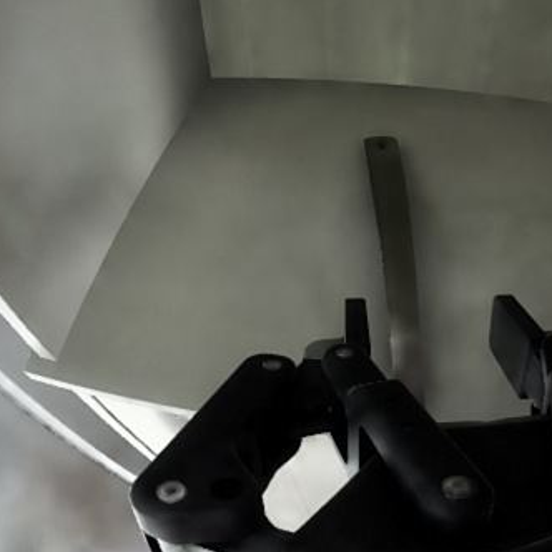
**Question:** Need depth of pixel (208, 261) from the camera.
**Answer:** ~26.8 centimetres.

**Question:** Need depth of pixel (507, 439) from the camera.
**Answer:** ~8.4 centimetres.

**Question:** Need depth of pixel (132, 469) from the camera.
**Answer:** ~64.6 centimetres.

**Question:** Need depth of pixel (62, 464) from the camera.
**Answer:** ~50.7 centimetres.

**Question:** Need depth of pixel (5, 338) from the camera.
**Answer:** ~39.6 centimetres.

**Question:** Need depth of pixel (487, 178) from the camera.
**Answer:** ~28.8 centimetres.

